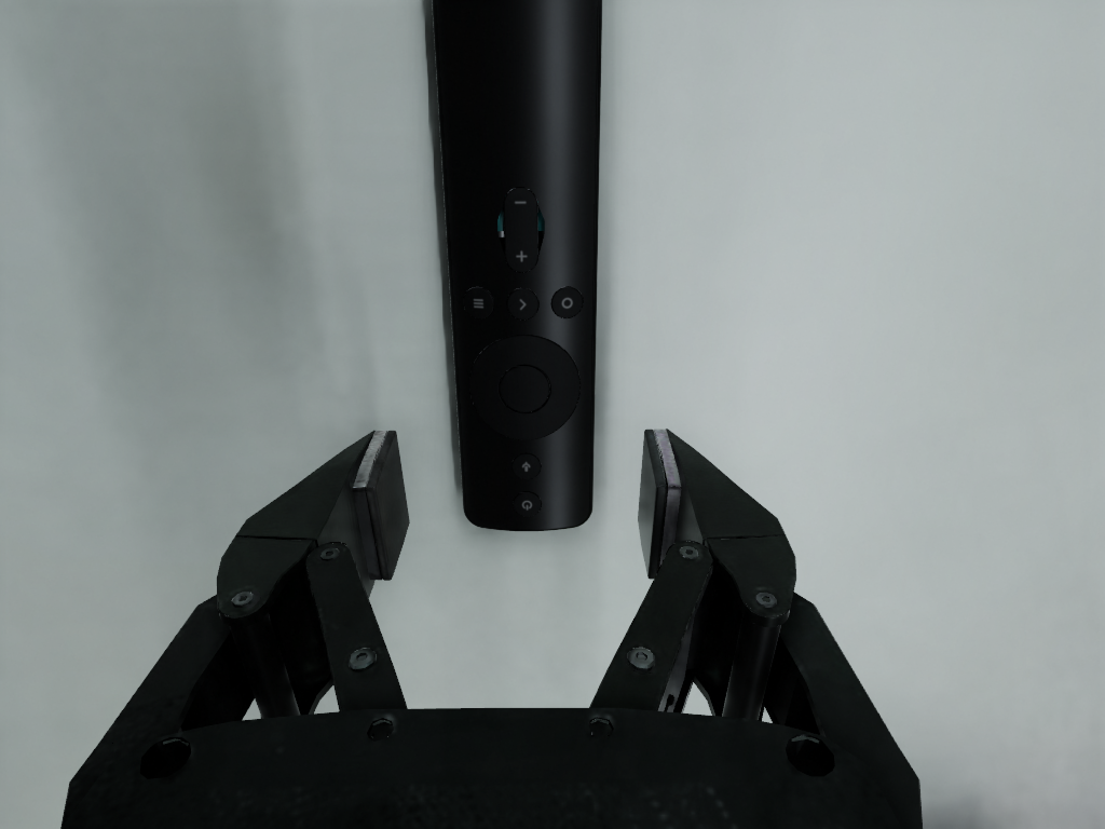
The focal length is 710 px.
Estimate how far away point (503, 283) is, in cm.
17.4
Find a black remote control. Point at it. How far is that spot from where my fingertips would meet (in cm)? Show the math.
Where the fingertips would meet: pixel (522, 469), depth ≈ 17.4 cm
Black remote control: pixel (513, 202), depth ≈ 16.6 cm
Forward = object depth - fingertip depth = 16.6 - 17.4 = -0.8 cm
Right of the fingertips ≈ -0.2 cm
Down from the fingertips ≈ -6.2 cm
Distance = √(forward² + right² + down²) = √((-0.8)² + (-0.2)² + (-6.2)²) = 6.3 cm
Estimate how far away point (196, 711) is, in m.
0.113
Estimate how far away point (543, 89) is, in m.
0.157
